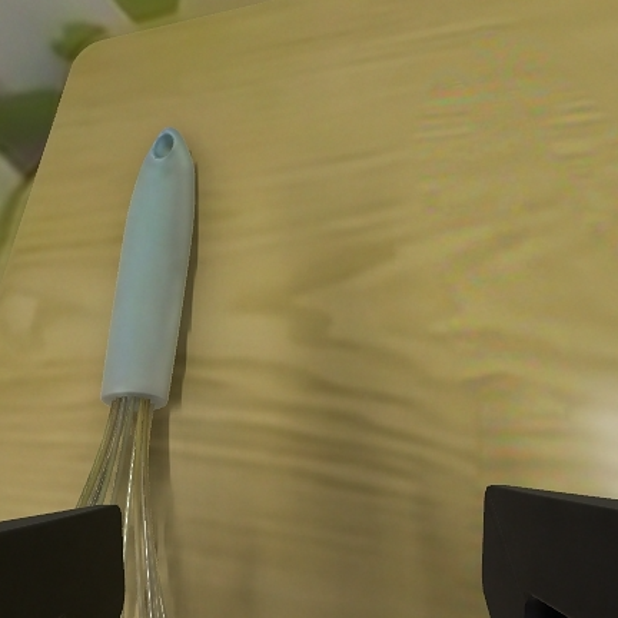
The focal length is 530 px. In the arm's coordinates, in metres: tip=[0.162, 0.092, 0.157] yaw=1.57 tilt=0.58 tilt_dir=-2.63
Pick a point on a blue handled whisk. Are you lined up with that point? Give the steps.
Blue handled whisk: pixel (146, 389)
Where the gripper would land: (416, 534)
Gap right in the picture ~ -0.081 m
Gap up in the picture ~ 0.044 m
Picture right, in the arm's axes = (cos(yaw), sin(yaw)) = (cos(1.57), sin(1.57)) = (0.001, 1.000)
Picture up, in the arm's axes = (-sin(yaw), cos(yaw)) = (-1.000, 0.001)
Move = gap right * picture right + gap up * picture up = -0.081 * (0.001, 1.000) + 0.044 * (-1.000, 0.001) = (-0.044, -0.081) m
Goal = tip + move = (0.162, 0.092) + (-0.044, -0.081) = (0.118, 0.011) m
Distance to move = sqrt((-0.044)**2 + (-0.081)**2) = 0.092 m
Lined up (within 0.02 m)? 0.092 >= 0.02, so no
